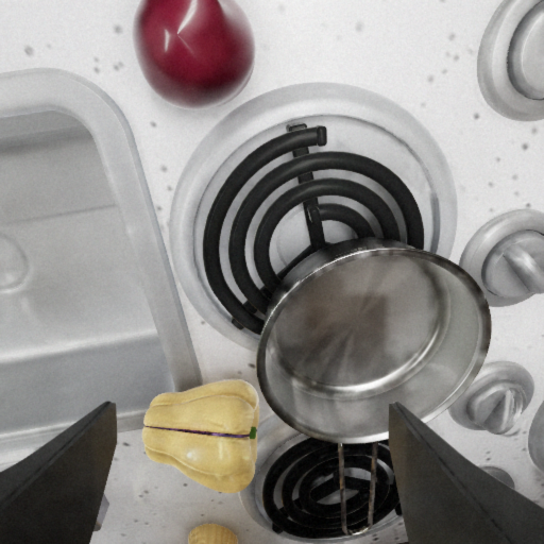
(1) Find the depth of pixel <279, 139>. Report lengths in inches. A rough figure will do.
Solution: 6 in
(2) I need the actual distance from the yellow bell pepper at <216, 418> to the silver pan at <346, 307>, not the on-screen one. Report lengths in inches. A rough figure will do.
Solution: 3 in
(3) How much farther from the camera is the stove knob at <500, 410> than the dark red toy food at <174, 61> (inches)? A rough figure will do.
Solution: 4 in
